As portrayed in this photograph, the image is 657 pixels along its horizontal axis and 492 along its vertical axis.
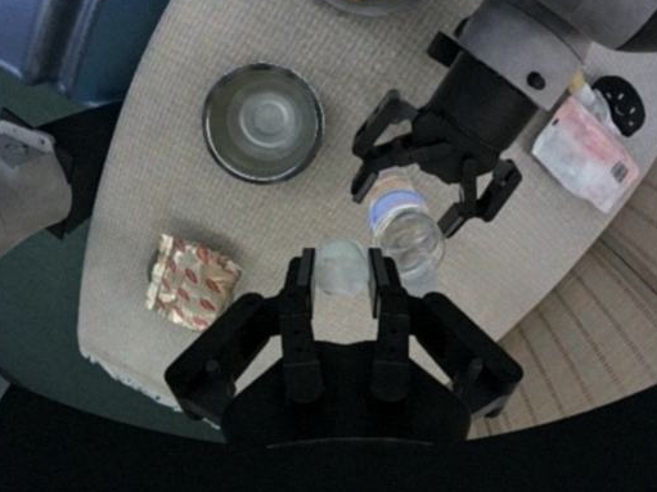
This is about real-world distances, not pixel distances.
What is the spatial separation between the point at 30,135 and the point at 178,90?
290 millimetres

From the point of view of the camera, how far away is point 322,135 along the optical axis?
33.8 centimetres

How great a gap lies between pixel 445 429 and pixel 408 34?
0.378 meters

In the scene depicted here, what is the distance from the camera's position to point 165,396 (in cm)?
68.8

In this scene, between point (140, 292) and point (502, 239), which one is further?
point (140, 292)

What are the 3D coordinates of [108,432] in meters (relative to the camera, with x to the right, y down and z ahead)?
(-0.022, 0.019, 0.025)

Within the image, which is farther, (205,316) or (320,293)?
(320,293)

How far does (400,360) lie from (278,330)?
0.208ft

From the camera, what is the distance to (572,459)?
0.022m

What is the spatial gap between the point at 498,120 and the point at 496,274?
34.7cm

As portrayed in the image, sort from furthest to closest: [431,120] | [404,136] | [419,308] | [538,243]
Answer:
[538,243]
[404,136]
[431,120]
[419,308]

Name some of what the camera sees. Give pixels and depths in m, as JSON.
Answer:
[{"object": "foil packet", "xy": [207, 281], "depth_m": 0.421}, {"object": "steel bowl", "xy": [275, 139], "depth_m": 0.387}]

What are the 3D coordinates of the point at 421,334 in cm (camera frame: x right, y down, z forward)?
(4.3, 4.1, 14.9)

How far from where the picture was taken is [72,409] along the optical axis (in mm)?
27

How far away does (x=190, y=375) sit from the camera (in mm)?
108

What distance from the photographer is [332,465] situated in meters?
0.025

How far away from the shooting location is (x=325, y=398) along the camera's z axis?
0.334 feet

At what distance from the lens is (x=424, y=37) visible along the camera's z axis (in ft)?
1.051
